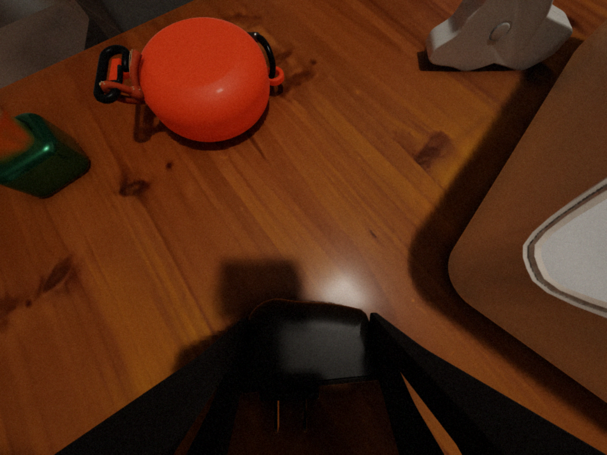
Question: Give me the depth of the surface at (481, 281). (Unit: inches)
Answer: 3.7in

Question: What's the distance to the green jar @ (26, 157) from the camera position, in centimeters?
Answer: 12.3cm

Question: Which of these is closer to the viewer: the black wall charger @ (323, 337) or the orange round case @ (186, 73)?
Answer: the black wall charger

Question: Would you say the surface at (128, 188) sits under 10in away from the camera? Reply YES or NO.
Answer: YES

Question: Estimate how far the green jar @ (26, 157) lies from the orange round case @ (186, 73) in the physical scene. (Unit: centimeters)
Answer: 10.3cm

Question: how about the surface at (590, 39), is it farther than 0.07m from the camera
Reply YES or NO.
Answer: YES

